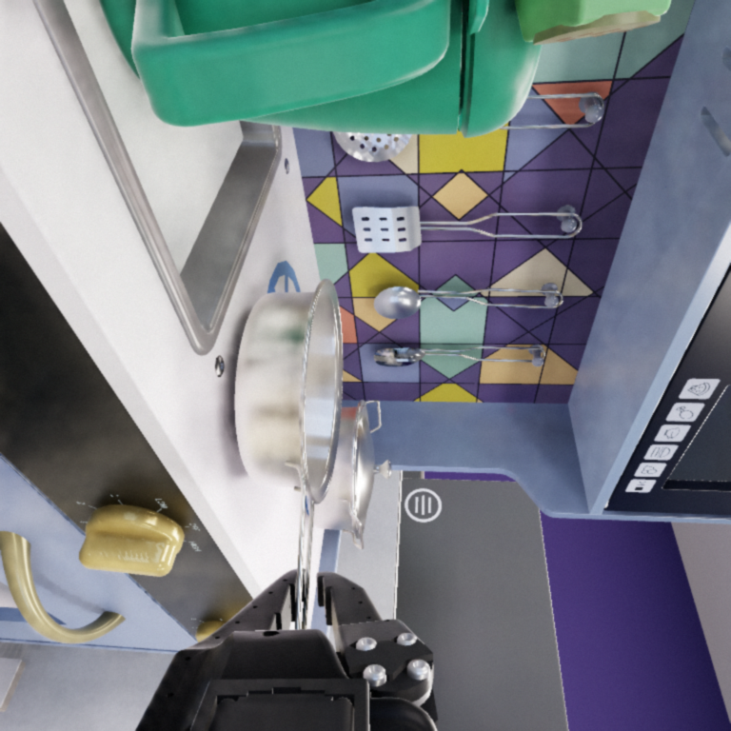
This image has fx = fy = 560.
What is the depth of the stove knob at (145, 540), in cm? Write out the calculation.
True size ≈ 3.8 cm
Edge pixels: (85, 534), (181, 545)
Size in pixels = √((181 − 85)² + (545 − 534)²) = 97 px
Distance = focal length × true size ÷ size in pixels = 560 × 3.8 ÷ 97 = 21.9 cm
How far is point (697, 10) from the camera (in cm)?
26.6
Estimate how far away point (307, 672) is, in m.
0.12
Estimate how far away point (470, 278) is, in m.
0.41
